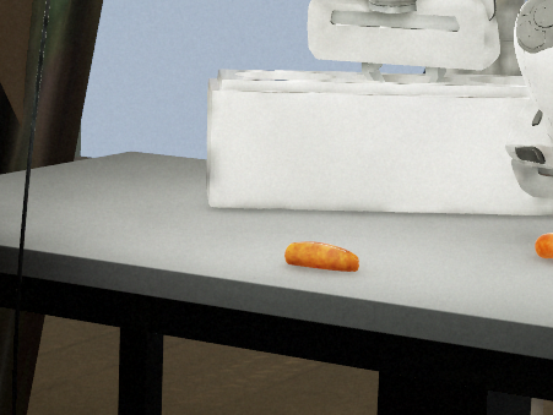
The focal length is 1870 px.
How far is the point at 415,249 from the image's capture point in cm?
170.0

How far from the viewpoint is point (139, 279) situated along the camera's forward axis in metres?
1.578

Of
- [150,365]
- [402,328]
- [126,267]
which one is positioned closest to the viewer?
[402,328]

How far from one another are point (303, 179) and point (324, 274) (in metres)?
0.326

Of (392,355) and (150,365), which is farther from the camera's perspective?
(150,365)

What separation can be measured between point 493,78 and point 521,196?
0.164 meters

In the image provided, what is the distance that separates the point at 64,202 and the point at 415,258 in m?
0.412

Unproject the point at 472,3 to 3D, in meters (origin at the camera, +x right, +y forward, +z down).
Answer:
(0.192, 1.861, -0.201)

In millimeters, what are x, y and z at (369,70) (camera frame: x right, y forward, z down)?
(96, 1950, -142)

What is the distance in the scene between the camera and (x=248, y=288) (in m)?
1.526

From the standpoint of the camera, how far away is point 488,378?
4.877ft

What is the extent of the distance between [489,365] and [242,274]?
219mm

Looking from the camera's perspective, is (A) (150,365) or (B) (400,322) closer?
(B) (400,322)

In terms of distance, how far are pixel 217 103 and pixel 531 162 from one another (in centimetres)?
31.7

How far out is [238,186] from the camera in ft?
6.161

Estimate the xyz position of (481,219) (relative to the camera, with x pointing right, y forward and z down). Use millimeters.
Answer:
(202, 1873, 12)

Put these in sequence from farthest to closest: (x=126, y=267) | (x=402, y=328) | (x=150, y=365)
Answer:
1. (x=150, y=365)
2. (x=126, y=267)
3. (x=402, y=328)

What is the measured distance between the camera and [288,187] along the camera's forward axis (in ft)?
6.173

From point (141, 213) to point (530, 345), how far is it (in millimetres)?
541

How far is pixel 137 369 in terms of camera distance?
2248 mm

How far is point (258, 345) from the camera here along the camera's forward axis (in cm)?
158.6

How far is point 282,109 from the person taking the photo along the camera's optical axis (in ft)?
6.130
